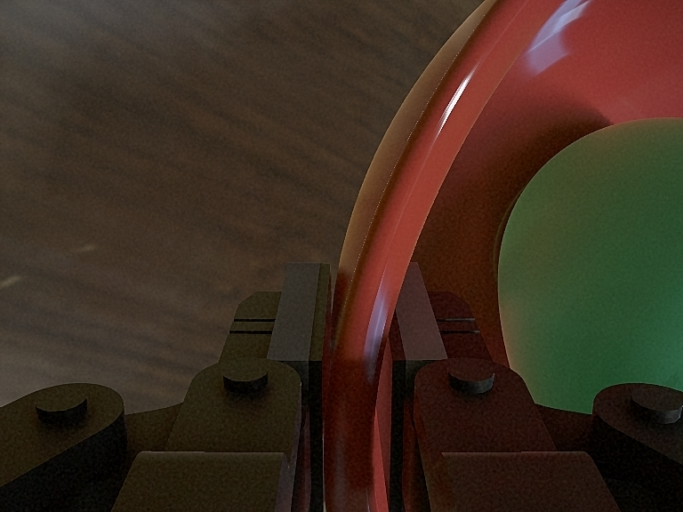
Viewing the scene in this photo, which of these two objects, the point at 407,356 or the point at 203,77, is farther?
the point at 203,77

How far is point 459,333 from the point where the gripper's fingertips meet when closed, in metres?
0.021

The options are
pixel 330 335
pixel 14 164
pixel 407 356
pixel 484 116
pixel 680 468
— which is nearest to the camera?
pixel 680 468

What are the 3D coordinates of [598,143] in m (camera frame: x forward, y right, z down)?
(0.139, 0.045, -0.019)

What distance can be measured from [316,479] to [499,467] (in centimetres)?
4.1

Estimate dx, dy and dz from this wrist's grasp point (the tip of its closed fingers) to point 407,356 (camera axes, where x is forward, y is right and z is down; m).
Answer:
(-0.031, 0.006, -0.001)

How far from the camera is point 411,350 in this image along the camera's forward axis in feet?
0.318

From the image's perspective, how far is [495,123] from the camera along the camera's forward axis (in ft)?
0.503

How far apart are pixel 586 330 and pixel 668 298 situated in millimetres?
13

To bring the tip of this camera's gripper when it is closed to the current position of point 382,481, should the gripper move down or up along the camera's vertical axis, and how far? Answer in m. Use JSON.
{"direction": "down", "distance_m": 0.027}

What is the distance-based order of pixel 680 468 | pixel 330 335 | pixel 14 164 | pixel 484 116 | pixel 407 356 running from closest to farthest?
pixel 680 468 < pixel 407 356 < pixel 330 335 < pixel 484 116 < pixel 14 164

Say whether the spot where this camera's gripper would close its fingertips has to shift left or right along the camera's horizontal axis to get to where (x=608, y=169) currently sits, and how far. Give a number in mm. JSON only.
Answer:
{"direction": "right", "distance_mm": 41}

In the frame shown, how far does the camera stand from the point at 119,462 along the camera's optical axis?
82mm

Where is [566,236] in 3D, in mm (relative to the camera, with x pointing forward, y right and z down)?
(125, 35, -3)

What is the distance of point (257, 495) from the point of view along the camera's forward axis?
61 millimetres

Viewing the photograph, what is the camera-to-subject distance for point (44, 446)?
7.6 centimetres

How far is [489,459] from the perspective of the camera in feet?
0.214

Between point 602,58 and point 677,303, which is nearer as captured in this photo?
point 677,303

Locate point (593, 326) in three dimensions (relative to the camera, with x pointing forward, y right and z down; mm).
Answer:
(113, 36, 10)

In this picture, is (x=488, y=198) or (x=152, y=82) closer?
(x=488, y=198)

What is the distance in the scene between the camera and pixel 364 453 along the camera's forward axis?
0.101m

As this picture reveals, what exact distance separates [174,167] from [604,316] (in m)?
0.115

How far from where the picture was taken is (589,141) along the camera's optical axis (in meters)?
0.143

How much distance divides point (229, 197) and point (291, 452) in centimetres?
13.3

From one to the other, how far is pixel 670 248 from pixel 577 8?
57 millimetres

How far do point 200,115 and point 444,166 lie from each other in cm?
11.2

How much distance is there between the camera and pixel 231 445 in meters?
0.076
